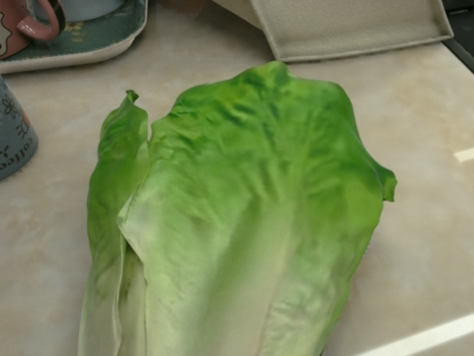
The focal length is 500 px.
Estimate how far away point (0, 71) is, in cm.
40.5
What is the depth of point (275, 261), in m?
0.187
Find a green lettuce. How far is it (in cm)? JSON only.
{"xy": [181, 237], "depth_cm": 18.3}
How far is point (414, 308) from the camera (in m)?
0.255
